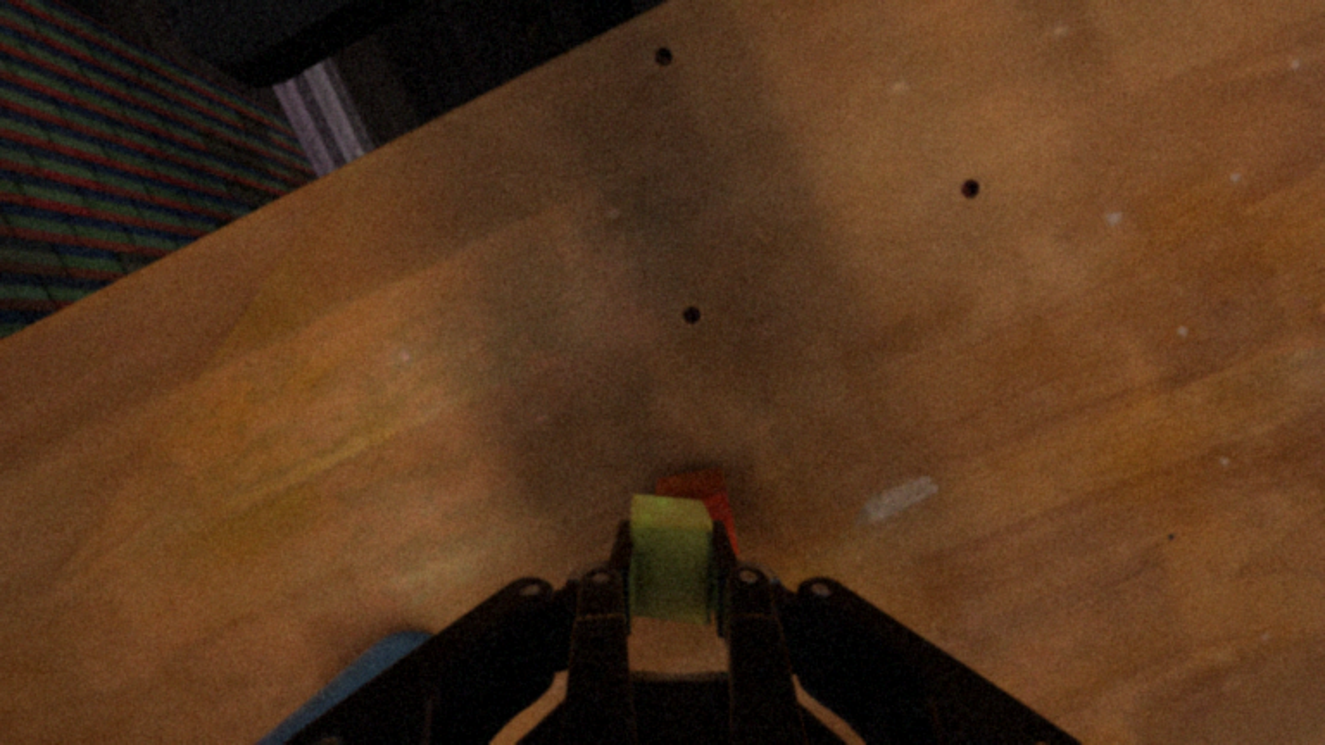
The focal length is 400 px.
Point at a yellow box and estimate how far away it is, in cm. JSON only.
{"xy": [678, 550], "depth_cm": 13.6}
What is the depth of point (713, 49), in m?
0.206
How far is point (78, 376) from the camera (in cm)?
22.9
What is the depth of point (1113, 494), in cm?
22.1
